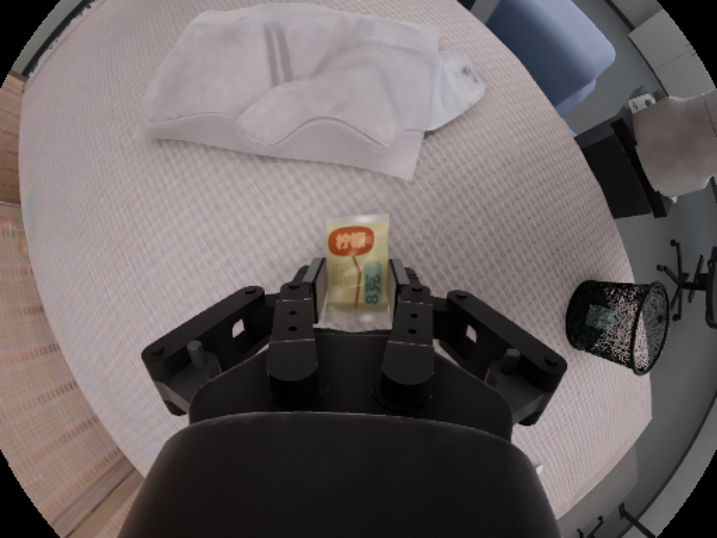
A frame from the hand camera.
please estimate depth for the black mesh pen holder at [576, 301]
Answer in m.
0.231
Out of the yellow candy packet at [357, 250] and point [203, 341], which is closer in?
point [203, 341]
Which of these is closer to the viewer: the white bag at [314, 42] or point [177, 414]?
point [177, 414]
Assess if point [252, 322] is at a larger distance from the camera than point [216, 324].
Yes.
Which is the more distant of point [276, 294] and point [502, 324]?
point [276, 294]
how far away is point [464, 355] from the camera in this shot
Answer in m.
0.102
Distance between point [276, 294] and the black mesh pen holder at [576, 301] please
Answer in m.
0.293
